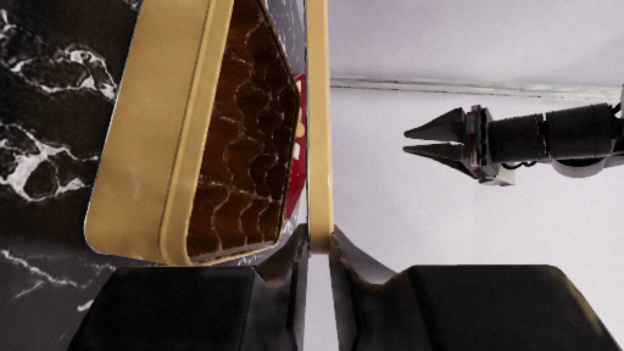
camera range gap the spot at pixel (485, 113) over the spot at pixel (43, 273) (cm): 21.5
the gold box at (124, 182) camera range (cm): 13.9
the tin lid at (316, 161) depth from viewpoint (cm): 13.1
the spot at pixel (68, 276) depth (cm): 13.5
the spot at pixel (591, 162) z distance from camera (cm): 31.9
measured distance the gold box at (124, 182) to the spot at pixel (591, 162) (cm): 46.4
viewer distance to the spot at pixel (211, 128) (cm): 18.5
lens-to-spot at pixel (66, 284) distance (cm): 13.4
